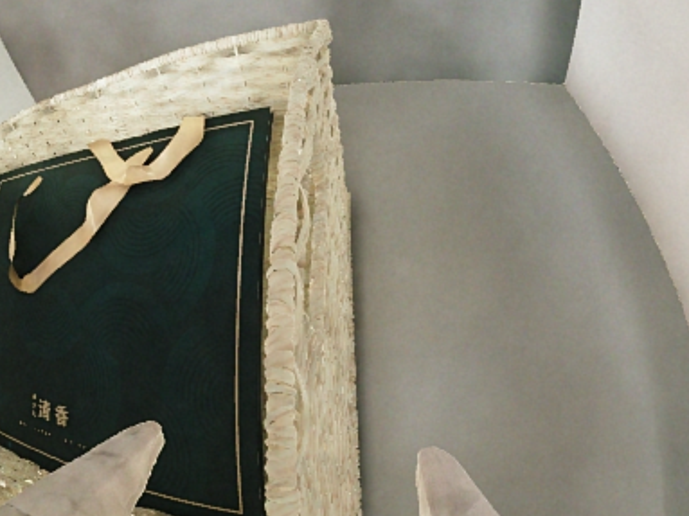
camera range to the point at (x=434, y=358): 212 mm
camera range to the point at (x=628, y=421): 164 mm
camera range to the point at (x=515, y=62): 350 mm
camera range to the point at (x=358, y=123): 351 mm
camera range to the point at (x=578, y=299): 216 mm
camera range to the point at (x=240, y=446): 168 mm
the point at (x=607, y=344) z-depth: 195 mm
Euclidean distance the point at (x=358, y=123) to the point at (x=607, y=344): 291 mm
